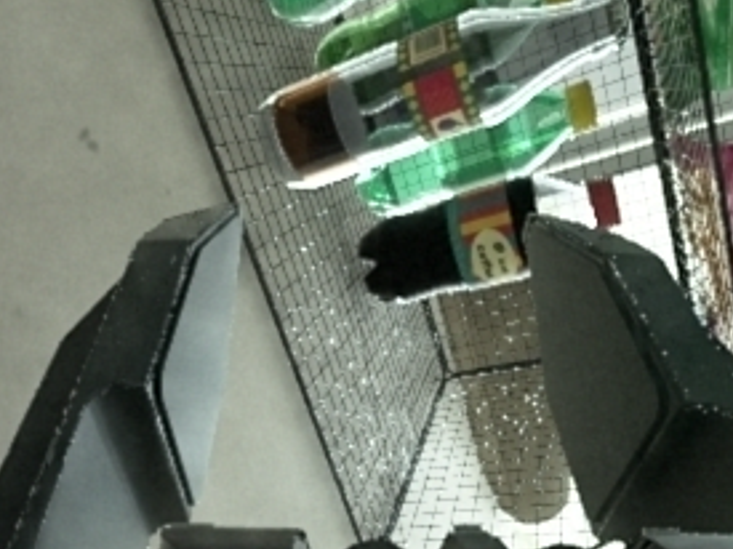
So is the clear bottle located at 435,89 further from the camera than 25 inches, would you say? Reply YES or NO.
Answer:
NO
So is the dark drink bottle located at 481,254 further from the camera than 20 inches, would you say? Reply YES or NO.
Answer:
NO
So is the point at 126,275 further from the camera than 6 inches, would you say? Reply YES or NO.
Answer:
NO
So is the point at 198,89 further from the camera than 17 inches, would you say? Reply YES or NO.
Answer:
NO
